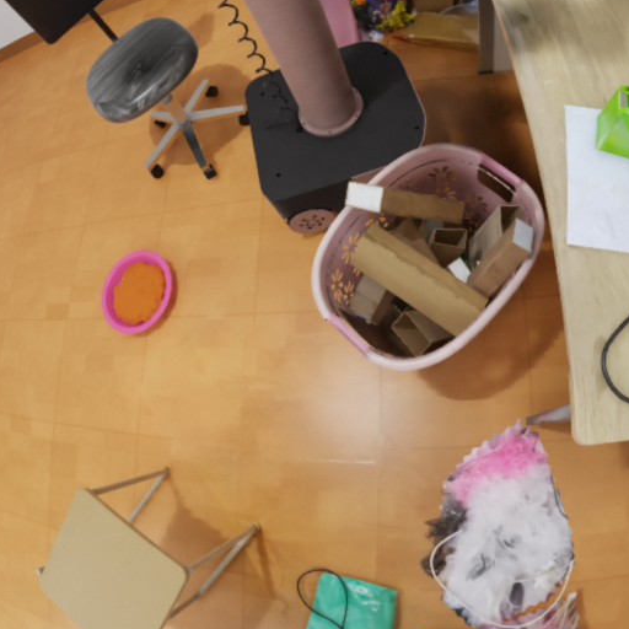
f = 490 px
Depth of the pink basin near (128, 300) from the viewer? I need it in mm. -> approx. 1610mm
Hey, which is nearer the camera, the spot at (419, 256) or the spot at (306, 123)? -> the spot at (419, 256)
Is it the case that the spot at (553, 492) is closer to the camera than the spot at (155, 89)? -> yes
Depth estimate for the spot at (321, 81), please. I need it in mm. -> approx. 1093mm
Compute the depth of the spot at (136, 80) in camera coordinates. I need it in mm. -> approx. 1277mm
